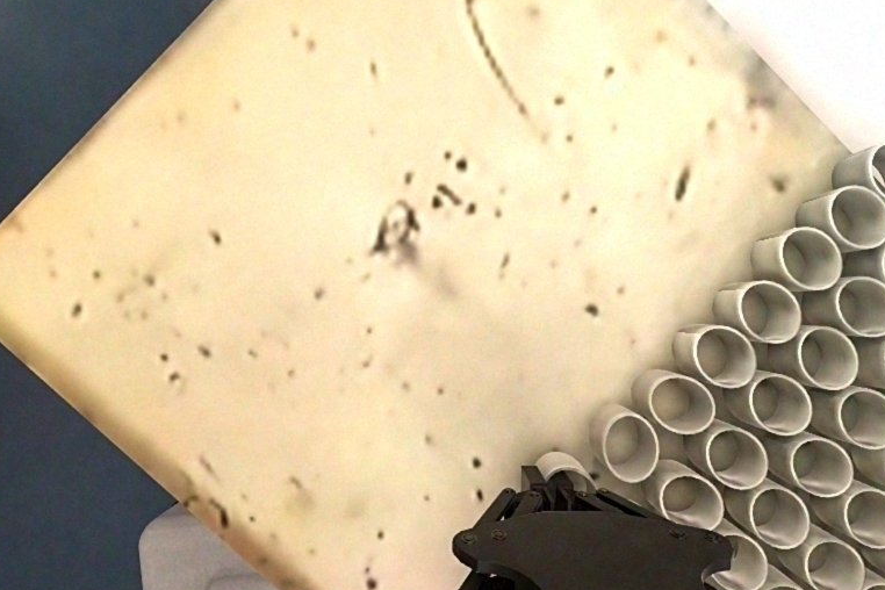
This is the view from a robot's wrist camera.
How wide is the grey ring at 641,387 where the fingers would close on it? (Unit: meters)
About 0.026 meters.
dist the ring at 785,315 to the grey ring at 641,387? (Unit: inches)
About 3.2 inches.
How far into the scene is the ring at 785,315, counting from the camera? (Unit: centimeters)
About 19.0 centimeters.
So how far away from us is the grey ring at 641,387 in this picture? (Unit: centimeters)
About 19.0 centimeters.
